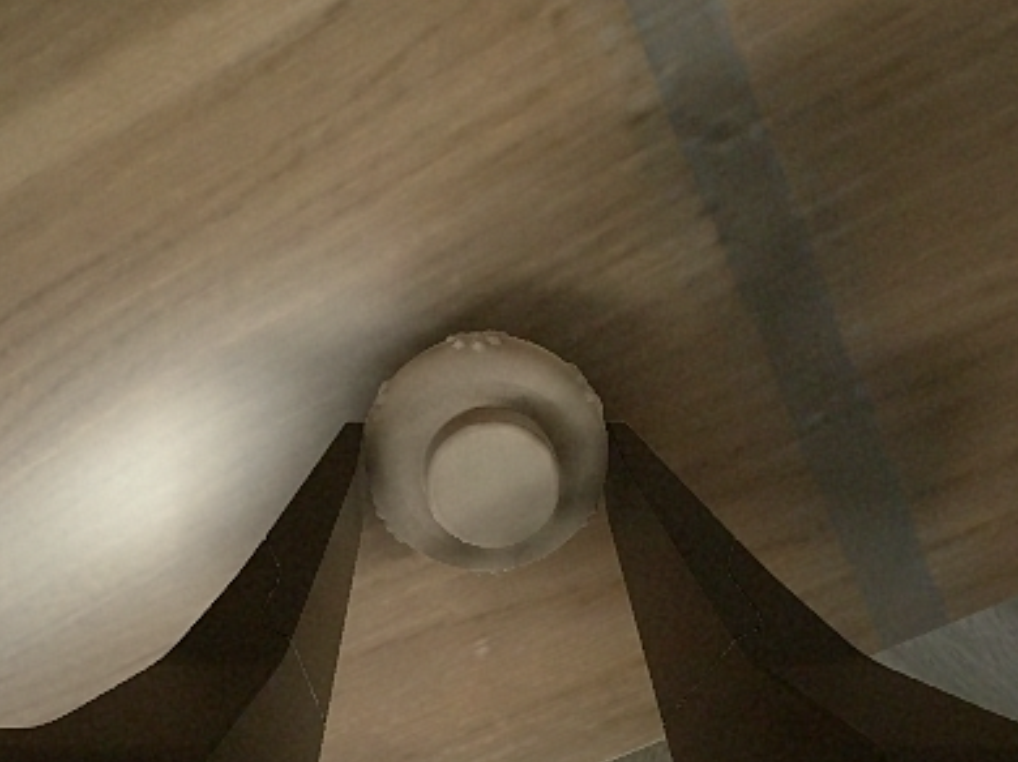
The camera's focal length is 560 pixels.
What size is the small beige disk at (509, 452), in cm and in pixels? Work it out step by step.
Physical span ≈ 4.9 cm
Endpoints: (366, 452), (607, 452)
Apparent span = 607 − 366 = 241 px
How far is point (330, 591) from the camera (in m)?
0.097
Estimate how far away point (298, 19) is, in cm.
12.4
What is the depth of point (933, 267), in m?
0.136
